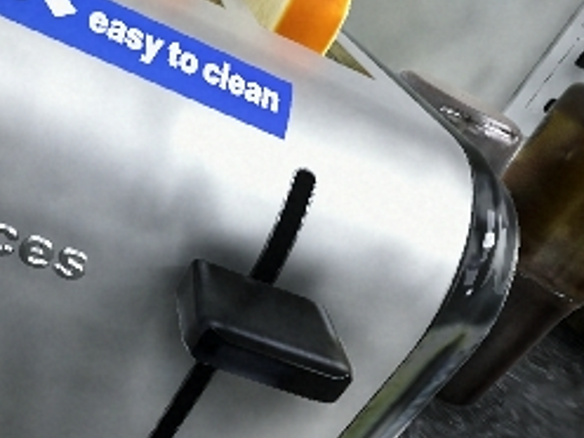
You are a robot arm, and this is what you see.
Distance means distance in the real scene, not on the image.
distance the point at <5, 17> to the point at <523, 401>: 52.9 centimetres
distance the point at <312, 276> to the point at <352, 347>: 2.2 centimetres
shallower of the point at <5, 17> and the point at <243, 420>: the point at <5, 17>
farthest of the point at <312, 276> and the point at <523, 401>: the point at <523, 401>
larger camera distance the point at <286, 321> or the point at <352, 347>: the point at <352, 347>
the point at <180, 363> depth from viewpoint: 15.3 centimetres
